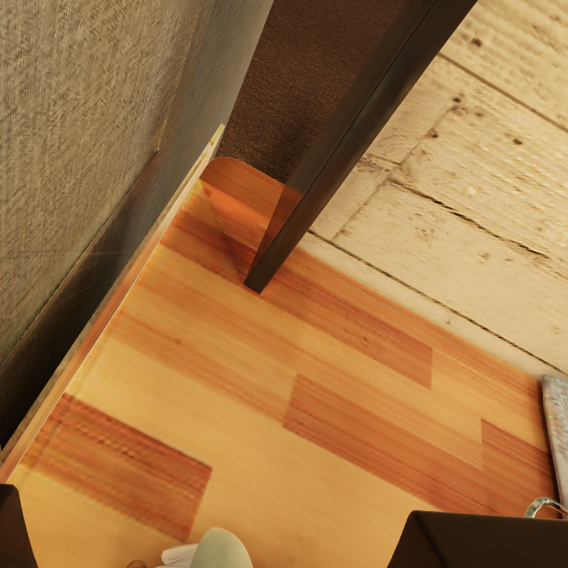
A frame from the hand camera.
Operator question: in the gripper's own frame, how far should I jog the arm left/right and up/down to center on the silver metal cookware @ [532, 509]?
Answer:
right 13.3 cm and down 2.1 cm
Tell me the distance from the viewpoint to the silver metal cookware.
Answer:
19.4 cm
